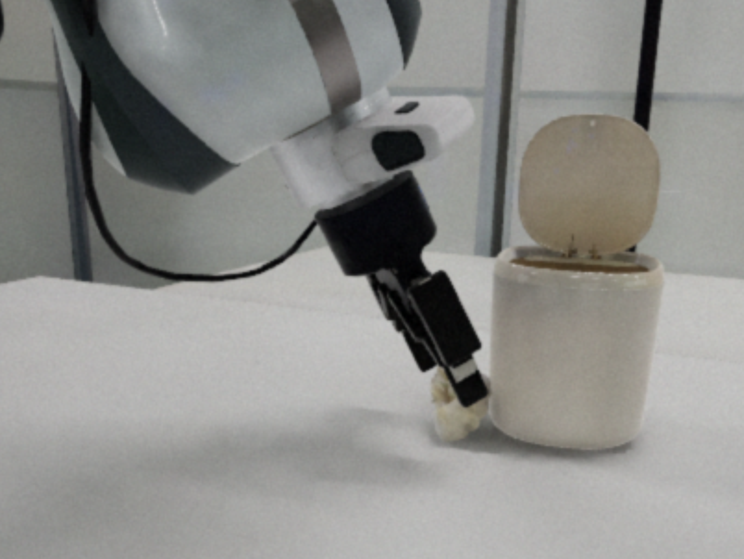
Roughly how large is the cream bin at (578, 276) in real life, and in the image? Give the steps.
Physical size: about 26.6 cm
Opposite edges: (568, 447), (588, 113)
Apparent size = sqrt((588 - 568)^2 + (447 - 113)^2) = 335 px
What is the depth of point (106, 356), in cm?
79.9
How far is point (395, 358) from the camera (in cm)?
82.4
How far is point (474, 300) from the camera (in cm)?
112.7
